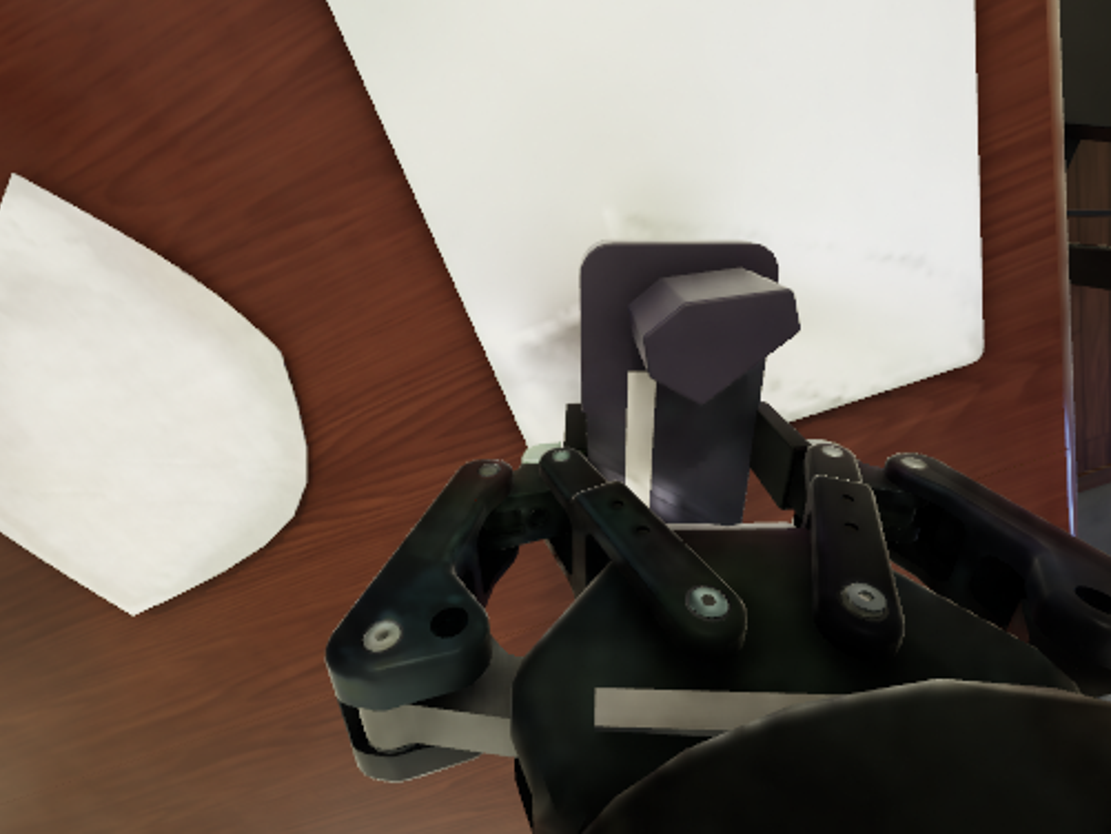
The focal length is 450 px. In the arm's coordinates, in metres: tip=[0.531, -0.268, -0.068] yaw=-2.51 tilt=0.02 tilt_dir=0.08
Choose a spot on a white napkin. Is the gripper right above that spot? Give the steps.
White napkin: at (67, 404)
Going straight down, the gripper lands at: (651, 393)
Offset right in the picture ~ -0.259 m
Offset up in the picture ~ -0.004 m
Picture right, in the arm's axes = (cos(yaw), sin(yaw)) = (cos(-2.51), sin(-2.51)) = (-0.807, -0.590)
Picture up, in the arm's axes = (-sin(yaw), cos(yaw)) = (0.590, -0.807)
Move = offset right * picture right + offset up * picture up = -0.259 * (-0.807, -0.590) + (-0.004) * (0.590, -0.807) = (0.207, 0.156) m
Target = tip + move = (0.531, -0.268) + (0.207, 0.156) = (0.738, -0.112) m
Length of the move = sqrt(0.207**2 + 0.156**2) = 0.259 m
Lined up (within 0.02 m)? 0.259 >= 0.02, so no
